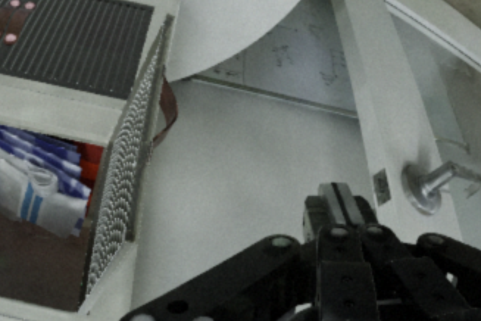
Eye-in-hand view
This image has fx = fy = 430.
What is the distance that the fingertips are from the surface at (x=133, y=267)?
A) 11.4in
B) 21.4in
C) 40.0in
A)
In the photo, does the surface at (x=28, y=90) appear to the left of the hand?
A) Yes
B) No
A)
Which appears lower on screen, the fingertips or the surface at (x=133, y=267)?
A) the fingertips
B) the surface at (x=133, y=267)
B)
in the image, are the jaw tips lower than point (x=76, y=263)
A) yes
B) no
B)
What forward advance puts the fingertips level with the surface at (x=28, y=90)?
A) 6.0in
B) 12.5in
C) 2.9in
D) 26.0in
B)
